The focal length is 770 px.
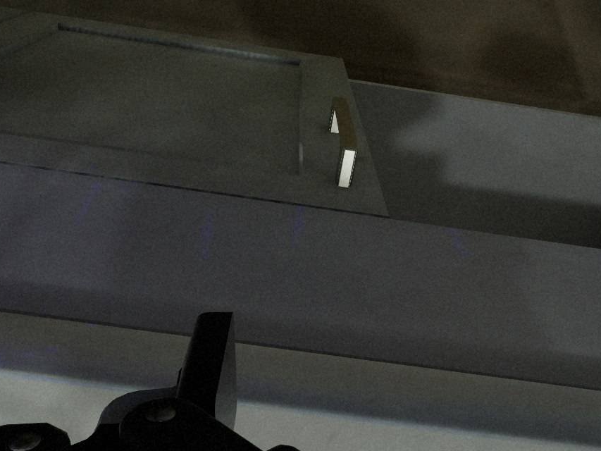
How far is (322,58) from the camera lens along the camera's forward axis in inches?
40.16

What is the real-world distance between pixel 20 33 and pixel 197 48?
0.217m

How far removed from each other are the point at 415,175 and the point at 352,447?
837 mm

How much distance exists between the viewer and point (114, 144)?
0.581 metres

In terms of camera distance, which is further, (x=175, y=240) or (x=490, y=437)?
(x=175, y=240)

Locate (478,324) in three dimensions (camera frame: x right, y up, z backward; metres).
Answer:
(0.088, -0.049, -0.380)

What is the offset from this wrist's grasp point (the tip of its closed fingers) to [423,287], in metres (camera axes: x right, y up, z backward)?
(0.036, -0.011, -0.240)

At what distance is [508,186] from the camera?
109.1 centimetres

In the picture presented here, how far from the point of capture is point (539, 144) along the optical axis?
3.502 feet

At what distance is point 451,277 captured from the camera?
427 mm

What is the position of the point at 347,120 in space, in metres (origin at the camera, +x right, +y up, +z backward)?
(0.036, 0.081, -0.594)

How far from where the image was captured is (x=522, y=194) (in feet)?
3.592

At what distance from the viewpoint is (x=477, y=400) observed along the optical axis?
288 mm

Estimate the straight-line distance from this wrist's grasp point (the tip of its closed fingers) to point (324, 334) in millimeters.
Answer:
181

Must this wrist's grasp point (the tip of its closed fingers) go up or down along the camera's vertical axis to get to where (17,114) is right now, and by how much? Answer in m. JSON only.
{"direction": "up", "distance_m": 0.110}

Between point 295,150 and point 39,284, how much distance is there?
0.324 m

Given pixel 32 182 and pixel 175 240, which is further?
pixel 32 182

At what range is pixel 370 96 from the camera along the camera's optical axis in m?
1.042

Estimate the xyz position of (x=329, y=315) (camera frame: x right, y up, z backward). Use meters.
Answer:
(0.014, -0.042, -0.365)

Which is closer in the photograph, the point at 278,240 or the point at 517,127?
the point at 278,240

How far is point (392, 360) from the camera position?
0.337m

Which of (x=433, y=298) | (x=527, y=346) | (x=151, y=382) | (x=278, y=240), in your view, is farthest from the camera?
(x=278, y=240)

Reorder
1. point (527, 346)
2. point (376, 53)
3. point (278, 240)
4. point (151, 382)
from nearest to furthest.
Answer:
1. point (151, 382)
2. point (527, 346)
3. point (278, 240)
4. point (376, 53)

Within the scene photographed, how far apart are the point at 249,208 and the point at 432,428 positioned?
236mm

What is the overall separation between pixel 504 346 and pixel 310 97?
47.7cm

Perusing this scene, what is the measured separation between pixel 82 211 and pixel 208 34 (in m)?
0.748

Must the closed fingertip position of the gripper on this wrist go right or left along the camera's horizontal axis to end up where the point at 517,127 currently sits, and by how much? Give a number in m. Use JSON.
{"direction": "right", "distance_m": 0.267}
